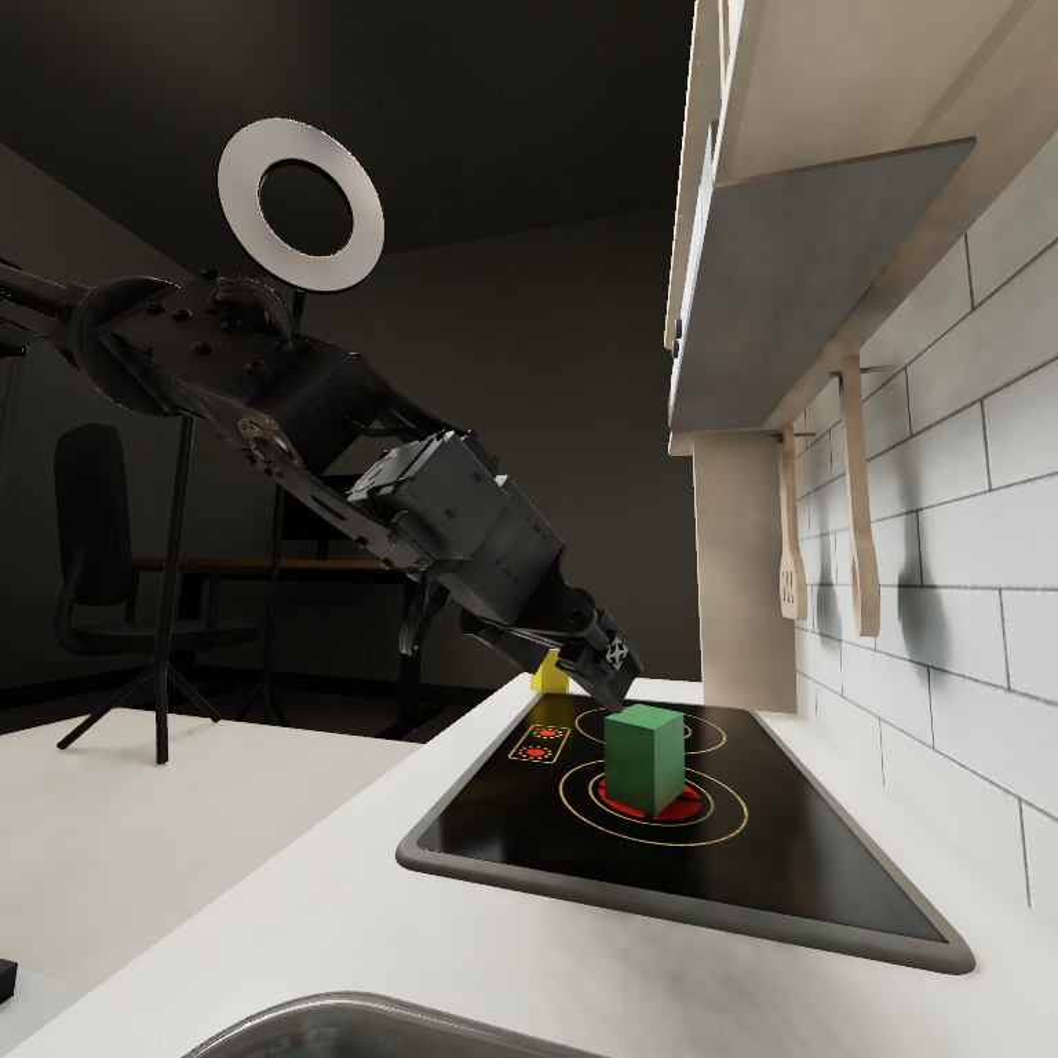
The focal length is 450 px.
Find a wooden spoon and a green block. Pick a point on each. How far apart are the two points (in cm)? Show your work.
Wooden spoon: pixel (853, 434), depth ~ 23.7 cm
Green block: pixel (649, 779), depth ~ 21.0 cm
Offset in the image plane ~ 20.3 cm
Depth offset = 23.7 - 21.0 = 2.7 cm
Distance = sqrt(offset in the image plane**2 + depth offset**2) = sqrt(20.3**2 + 2.7**2) = 20.5 cm
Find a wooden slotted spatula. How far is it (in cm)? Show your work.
Pixel: (796, 572)
Opposite edges: (790, 423), (794, 619)
Size in pixels = sqrt((794 - 790)**2 + (619 - 423)**2) = 196 px
Actual size ~ 15.0 cm
Depth = focal length * actual size / size in pixels = 450 * 15.0 / 196 = 34.4 cm
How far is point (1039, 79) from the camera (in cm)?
12.9
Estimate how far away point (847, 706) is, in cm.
29.6
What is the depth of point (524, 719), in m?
0.348
